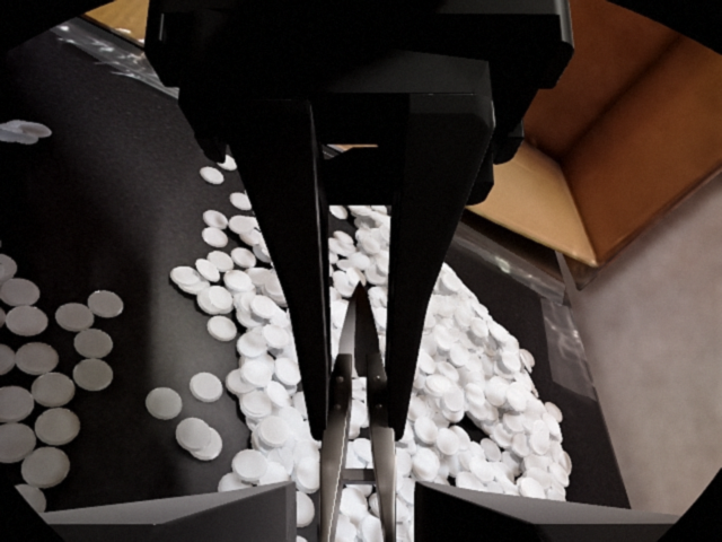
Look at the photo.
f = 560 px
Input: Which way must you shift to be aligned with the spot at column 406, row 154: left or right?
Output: Right
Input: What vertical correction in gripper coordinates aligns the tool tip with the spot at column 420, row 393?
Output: 3.3 centimeters down
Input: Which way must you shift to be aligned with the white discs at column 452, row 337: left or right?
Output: Right
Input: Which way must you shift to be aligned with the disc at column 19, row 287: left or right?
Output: Left
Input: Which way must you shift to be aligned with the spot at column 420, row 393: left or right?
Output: Right
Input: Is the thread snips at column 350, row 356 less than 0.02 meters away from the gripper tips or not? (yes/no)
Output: No
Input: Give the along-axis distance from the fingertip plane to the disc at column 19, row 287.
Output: 13.1 centimeters
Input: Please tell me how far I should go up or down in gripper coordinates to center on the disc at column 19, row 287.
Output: 3.6 centimeters up
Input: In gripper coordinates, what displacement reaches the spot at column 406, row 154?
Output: 1.1 centimeters right / 7.6 centimeters up / 0.8 centimeters forward
